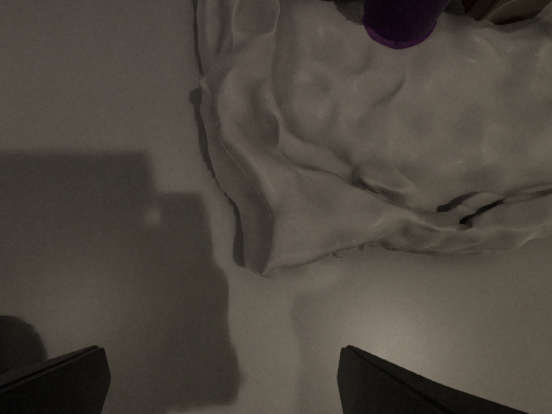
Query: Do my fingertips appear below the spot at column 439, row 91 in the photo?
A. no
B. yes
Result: B
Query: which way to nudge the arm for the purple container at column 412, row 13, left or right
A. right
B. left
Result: A
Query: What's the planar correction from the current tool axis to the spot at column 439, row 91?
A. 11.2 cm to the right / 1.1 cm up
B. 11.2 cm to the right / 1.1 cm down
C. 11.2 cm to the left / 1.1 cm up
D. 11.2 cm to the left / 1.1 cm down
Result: A
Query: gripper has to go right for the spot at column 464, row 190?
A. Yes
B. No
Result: A
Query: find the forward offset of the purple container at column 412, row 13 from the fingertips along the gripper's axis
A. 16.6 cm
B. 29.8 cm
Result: A
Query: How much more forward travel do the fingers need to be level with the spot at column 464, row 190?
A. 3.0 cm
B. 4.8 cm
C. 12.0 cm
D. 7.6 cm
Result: C
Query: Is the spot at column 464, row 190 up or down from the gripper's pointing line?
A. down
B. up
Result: A
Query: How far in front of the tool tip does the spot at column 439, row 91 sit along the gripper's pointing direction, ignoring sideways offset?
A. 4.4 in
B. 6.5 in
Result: B
